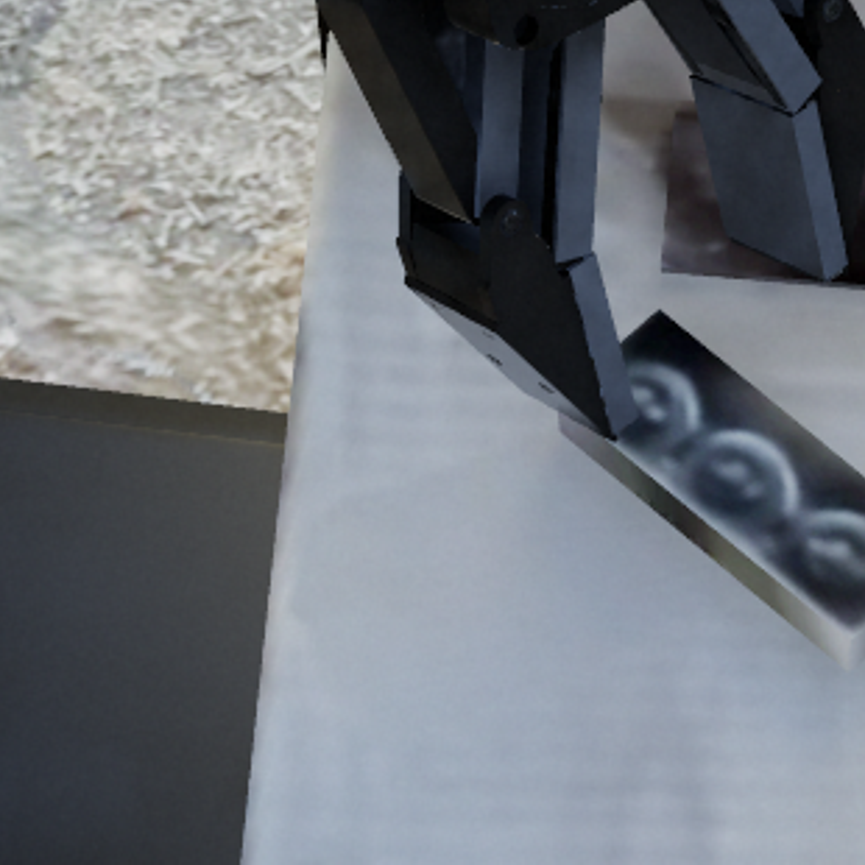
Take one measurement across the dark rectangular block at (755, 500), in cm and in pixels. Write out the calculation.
True size ≈ 3.0 cm
Edge pixels: (709, 557), (811, 433)
Size in the image = sqrt((811 - 709)^2 + (557 - 433)^2) = 161 px
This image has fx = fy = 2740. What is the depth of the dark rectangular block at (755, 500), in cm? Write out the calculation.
Distance from the camera = focal length * true size / size in the image = 2740 * 3.0 / 161 = 51.1 cm
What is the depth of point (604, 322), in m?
0.470
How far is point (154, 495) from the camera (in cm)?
132.4
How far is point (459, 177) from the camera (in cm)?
44.5
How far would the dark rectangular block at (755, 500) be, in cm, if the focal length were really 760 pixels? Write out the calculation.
Distance from the camera = focal length * true size / size in the image = 760 * 3.0 / 161 = 14.2 cm
